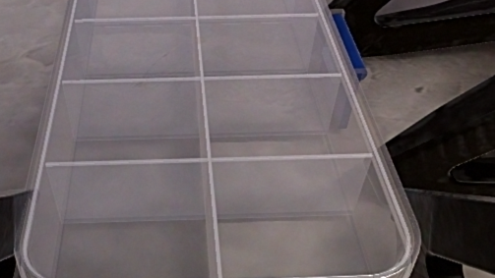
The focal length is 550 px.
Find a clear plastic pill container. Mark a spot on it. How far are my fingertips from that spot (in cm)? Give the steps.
Where the fingertips would meet: pixel (216, 222), depth ≈ 10.5 cm
Clear plastic pill container: pixel (195, 154), depth ≈ 10.0 cm
Ahead = object depth − fingertip depth = 10.0 − 10.5 = -0.5 cm
Right of the fingertips ≈ -0.4 cm
Down from the fingertips ≈ -1.3 cm
Straight-line distance = √(ahead² + right² + down²) = √((-0.5)² + (-0.4)² + (-1.3)²) = 1.4 cm
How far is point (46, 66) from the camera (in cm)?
15.9
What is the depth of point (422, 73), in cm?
15.3
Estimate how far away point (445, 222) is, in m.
0.084
